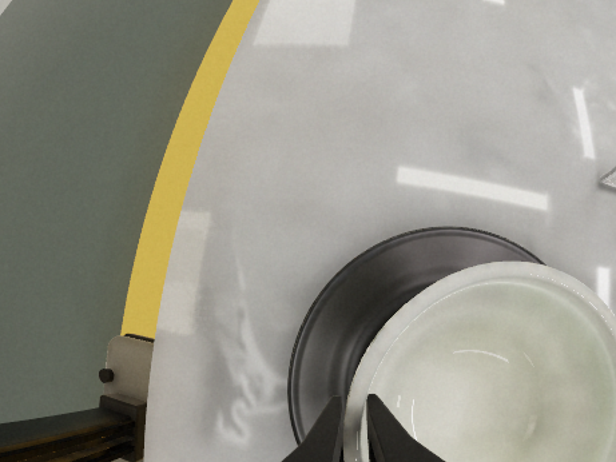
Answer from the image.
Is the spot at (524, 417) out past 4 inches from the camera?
yes
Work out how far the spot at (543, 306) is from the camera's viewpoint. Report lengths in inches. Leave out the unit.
4.5
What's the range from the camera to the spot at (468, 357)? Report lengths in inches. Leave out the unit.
5.5
